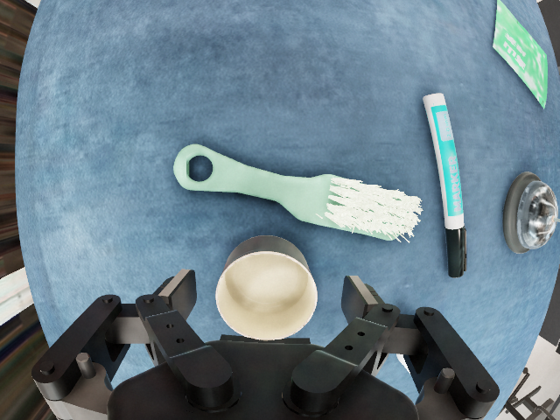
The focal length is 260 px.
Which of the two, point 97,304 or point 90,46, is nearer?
point 97,304

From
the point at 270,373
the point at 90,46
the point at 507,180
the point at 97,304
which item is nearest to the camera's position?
the point at 270,373

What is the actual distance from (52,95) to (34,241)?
0.438 ft

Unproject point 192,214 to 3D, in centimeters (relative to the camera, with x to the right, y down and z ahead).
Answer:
(-5.9, 0.3, 17.2)

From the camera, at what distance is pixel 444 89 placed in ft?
0.549

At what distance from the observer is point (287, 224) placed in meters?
0.176

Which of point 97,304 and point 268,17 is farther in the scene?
point 268,17

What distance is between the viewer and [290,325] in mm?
152

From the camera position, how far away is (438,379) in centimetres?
5.8

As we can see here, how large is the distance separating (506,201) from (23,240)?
18.09 inches

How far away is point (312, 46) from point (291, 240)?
138 mm

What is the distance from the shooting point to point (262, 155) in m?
0.169

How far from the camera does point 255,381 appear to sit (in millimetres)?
61

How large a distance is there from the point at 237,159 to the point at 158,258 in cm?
9.1

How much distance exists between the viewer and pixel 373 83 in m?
0.165

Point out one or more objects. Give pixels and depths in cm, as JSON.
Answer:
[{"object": "black cup", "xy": [267, 288], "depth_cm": 17.6}, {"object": "light green brush", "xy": [303, 197], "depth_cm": 16.7}, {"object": "silver call bell", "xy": [522, 232], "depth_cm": 16.5}, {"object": "green packet", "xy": [528, 52], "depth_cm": 15.4}]

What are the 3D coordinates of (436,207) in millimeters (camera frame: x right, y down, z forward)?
(122, -2, 180)

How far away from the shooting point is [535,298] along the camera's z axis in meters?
0.206
